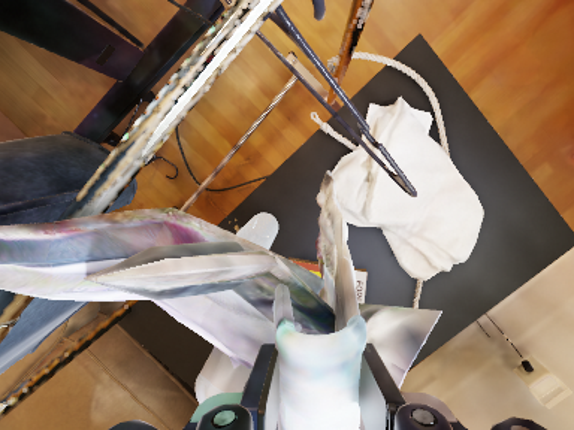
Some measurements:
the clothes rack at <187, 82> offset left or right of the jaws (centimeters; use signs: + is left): 7
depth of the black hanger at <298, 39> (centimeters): 23
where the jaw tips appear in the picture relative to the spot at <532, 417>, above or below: above
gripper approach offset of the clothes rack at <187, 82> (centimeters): 5
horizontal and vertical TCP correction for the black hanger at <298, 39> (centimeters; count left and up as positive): [1, 21]
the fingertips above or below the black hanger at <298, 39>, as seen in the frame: below
